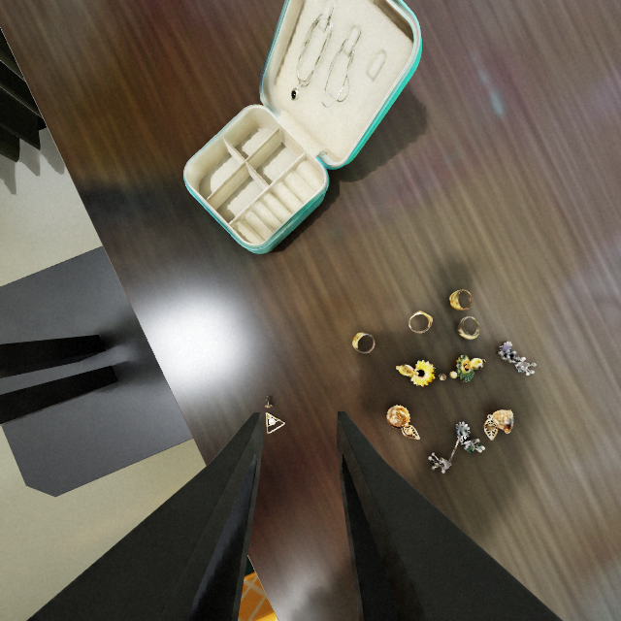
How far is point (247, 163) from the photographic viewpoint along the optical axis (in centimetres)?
21.9

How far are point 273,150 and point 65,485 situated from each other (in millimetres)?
1030

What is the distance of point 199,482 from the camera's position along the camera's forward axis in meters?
0.060

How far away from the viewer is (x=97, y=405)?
0.726 meters

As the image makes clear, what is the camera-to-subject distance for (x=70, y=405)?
2.376 ft

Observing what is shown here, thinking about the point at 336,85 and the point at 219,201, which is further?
the point at 219,201

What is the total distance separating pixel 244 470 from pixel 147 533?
0.030 m

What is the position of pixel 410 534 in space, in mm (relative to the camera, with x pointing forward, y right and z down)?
(47, 18, 40)

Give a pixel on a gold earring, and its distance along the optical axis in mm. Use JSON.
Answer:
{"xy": [397, 416], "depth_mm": 244}

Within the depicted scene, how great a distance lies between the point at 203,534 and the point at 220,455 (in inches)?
0.93

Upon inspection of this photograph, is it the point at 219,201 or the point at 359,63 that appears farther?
the point at 219,201

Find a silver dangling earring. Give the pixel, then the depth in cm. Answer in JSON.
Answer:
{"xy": [506, 348], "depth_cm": 24.0}

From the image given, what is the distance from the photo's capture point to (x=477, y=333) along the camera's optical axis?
242mm

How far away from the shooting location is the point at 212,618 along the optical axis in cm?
6.5

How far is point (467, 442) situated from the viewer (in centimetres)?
24.0

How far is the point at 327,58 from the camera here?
191 mm

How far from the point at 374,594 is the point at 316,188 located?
0.240 meters

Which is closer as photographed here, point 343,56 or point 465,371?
point 343,56

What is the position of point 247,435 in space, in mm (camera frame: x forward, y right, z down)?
(82, -20, 40)
